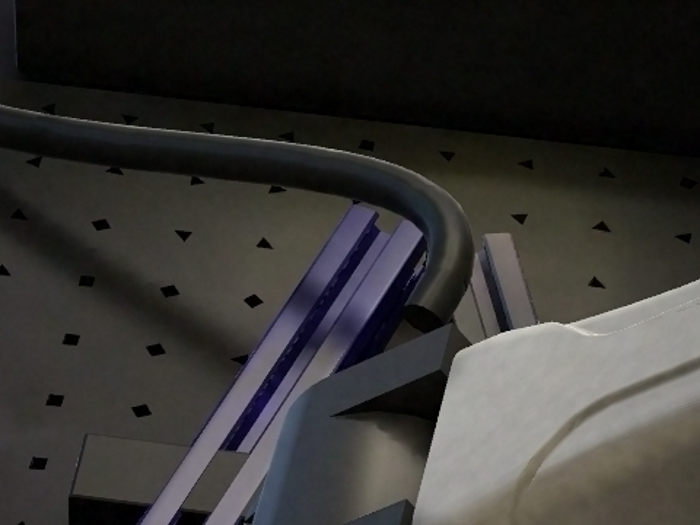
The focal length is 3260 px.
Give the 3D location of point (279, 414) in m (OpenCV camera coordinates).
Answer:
(-0.020, 0.043, 0.910)

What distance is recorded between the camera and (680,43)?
102.2 centimetres

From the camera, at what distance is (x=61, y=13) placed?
104.7 centimetres

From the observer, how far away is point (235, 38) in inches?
41.11

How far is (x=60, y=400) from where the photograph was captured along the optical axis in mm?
948

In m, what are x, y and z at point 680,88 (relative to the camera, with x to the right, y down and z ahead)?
(0.105, -0.055, 1.034)

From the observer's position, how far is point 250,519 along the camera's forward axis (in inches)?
30.41

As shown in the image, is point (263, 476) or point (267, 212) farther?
point (267, 212)

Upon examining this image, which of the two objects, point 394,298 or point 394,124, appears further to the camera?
point 394,124

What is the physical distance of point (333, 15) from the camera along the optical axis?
1033mm

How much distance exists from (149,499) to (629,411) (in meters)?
0.26

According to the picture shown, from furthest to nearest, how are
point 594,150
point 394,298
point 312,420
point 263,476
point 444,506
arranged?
point 594,150, point 394,298, point 263,476, point 312,420, point 444,506

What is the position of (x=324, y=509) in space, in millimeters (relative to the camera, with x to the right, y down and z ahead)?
(-5, 53, 697)

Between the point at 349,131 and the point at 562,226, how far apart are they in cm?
7.8

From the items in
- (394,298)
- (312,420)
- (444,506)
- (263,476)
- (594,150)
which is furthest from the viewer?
(594,150)

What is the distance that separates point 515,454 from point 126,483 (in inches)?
9.57

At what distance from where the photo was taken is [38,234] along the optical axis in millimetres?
996

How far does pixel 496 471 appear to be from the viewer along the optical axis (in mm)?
666

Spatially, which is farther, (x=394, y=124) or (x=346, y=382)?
(x=394, y=124)

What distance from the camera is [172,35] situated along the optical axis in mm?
1047

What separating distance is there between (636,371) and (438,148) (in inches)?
14.99

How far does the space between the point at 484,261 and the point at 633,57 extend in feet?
0.33

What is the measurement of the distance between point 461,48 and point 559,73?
0.105 ft
